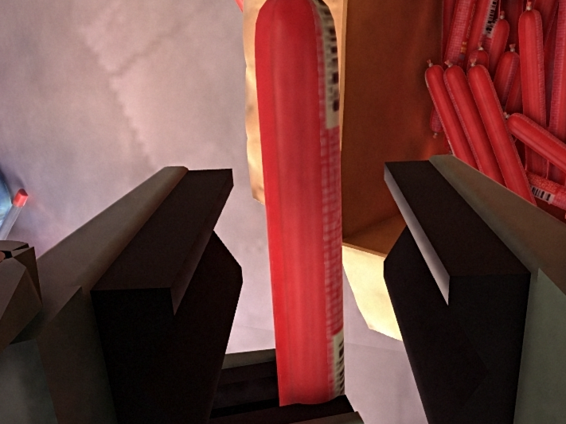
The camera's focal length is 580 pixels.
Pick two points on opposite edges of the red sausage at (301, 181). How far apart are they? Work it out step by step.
Real span ≈ 1.7 cm
Edge pixels: (263, 184), (340, 179)
Span in the image = √((340 - 263)² + (184 - 179)²) = 77 px
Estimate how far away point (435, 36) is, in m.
0.520
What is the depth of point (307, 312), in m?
0.136
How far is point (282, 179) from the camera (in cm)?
12.4
